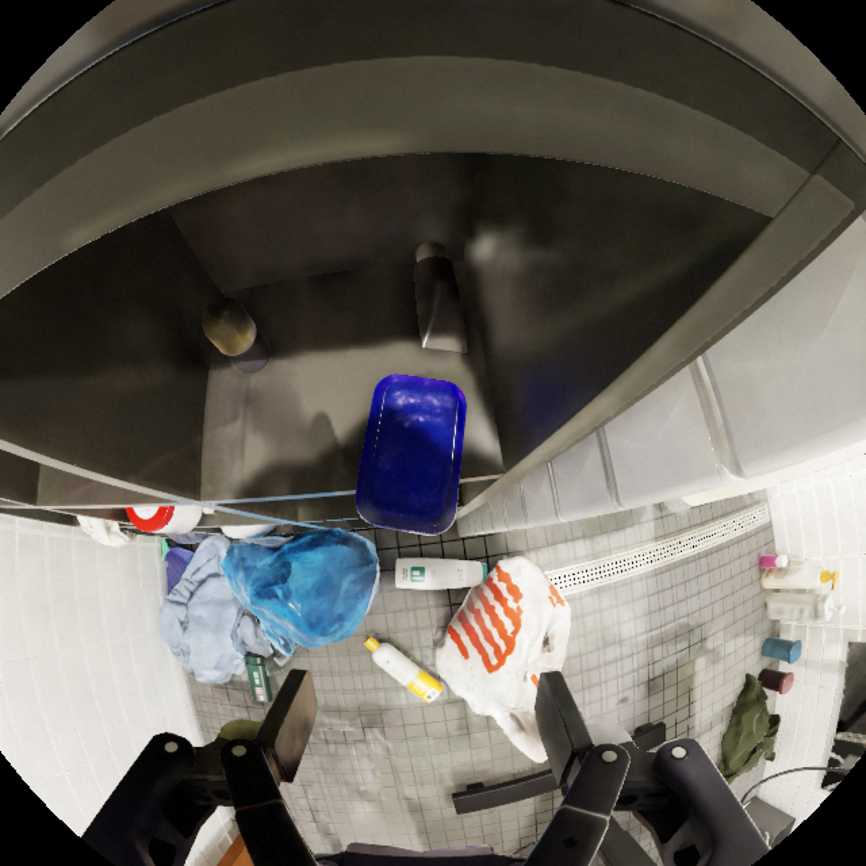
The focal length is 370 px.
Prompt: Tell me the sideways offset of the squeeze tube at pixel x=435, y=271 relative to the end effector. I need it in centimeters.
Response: Right 0.4 cm

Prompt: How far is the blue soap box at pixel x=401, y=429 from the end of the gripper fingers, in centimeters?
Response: About 15.3 cm

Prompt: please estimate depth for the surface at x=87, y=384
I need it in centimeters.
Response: About 13.3 cm

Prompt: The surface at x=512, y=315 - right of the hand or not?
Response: Yes

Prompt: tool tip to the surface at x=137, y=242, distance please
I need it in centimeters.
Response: About 29.3 cm

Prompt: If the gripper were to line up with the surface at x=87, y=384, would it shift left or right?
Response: Left

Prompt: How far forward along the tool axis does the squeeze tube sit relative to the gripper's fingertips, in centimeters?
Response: About 17.7 cm

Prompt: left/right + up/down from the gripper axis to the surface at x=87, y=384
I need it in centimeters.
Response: Left 17.9 cm and up 11.4 cm

